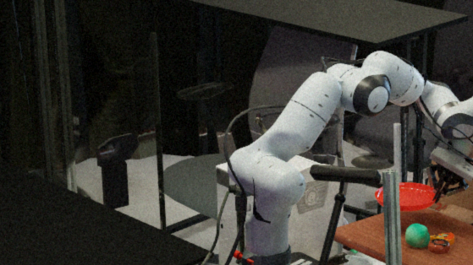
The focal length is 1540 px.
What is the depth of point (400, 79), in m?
3.949
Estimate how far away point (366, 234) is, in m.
4.411
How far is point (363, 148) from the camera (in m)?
6.013
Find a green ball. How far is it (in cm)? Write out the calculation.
Position in the image: (422, 240)
Opposite edges: (405, 235), (429, 235)
Size in the image = 429 − 405 = 24 px
Actual size ≈ 6.8 cm
Distance from the camera = focal length × actual size / size in the image = 1540 × 6.8 / 24 = 436.3 cm
